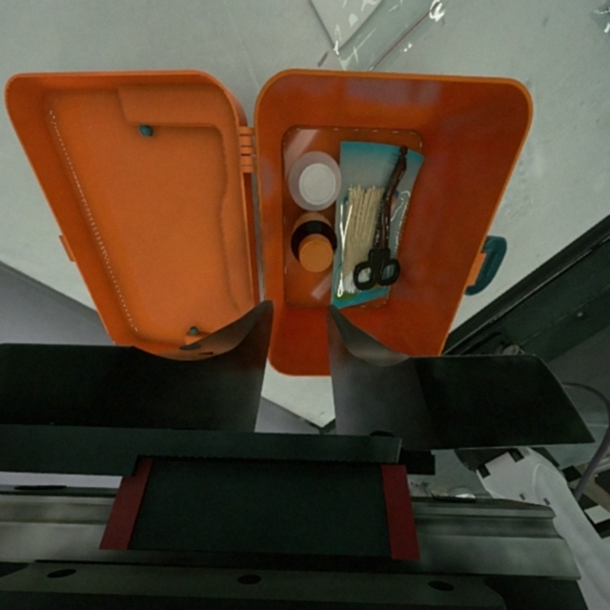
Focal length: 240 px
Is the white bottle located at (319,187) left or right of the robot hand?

Right

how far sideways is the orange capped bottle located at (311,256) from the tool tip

0.8cm to the right

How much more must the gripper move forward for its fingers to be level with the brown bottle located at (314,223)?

9.8cm

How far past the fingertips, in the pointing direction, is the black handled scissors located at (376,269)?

10.6cm

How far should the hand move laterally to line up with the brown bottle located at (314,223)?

1.0cm to the right

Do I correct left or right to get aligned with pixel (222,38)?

Left

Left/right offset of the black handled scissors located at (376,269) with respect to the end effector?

8.5cm to the right

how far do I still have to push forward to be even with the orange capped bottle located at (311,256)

6.0cm

